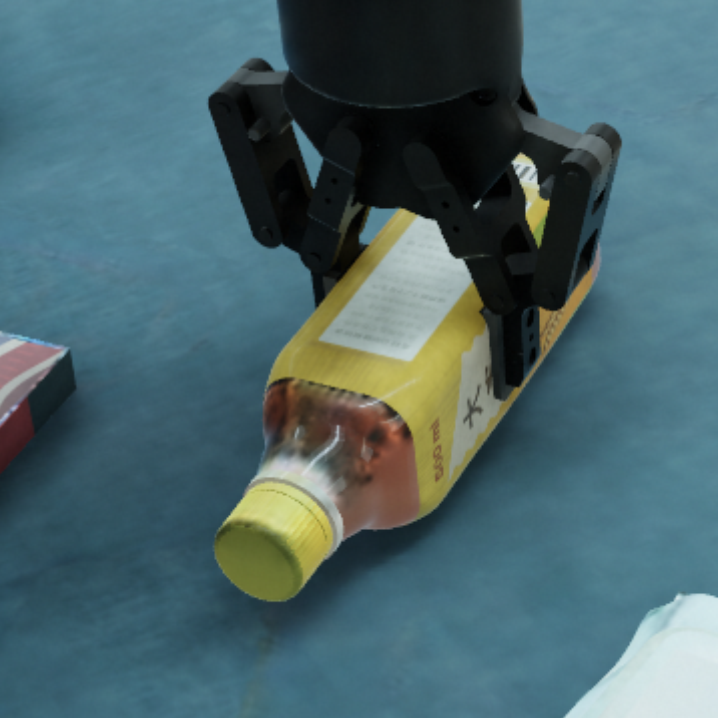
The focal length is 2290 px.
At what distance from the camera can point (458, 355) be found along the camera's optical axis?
2.396 feet

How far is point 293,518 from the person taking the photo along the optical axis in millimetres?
691

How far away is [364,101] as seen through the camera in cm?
68.0

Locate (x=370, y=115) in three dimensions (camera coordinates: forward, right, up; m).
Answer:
(0.716, 0.003, 0.076)

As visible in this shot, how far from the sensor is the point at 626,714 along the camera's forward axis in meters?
0.586

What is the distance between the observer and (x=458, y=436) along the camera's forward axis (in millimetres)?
742

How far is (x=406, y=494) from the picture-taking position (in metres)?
0.722

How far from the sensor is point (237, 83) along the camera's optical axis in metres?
0.743

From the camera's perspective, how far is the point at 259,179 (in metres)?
0.753

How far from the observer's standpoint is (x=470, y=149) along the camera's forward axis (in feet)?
2.313
